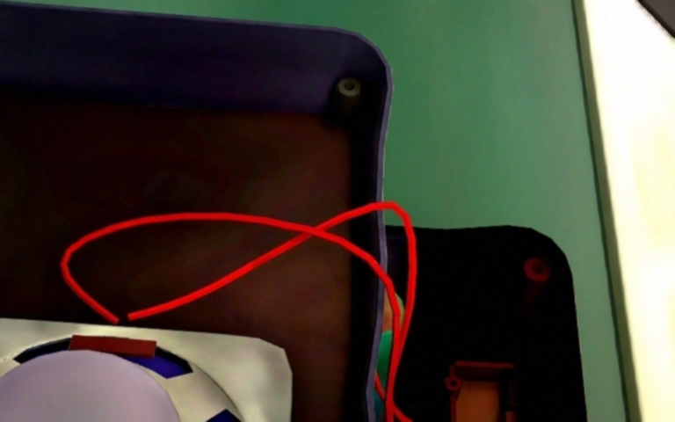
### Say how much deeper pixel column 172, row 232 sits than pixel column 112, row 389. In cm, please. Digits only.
6.9

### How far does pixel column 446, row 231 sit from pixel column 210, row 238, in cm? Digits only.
7.5

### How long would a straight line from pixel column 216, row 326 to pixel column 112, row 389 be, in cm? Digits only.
5.7

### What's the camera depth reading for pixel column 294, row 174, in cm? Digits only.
36.0

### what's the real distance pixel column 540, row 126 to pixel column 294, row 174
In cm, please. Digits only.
17.2

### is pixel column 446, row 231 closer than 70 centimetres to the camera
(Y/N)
Y.

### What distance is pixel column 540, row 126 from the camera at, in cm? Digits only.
49.8

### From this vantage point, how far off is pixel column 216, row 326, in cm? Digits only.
32.6

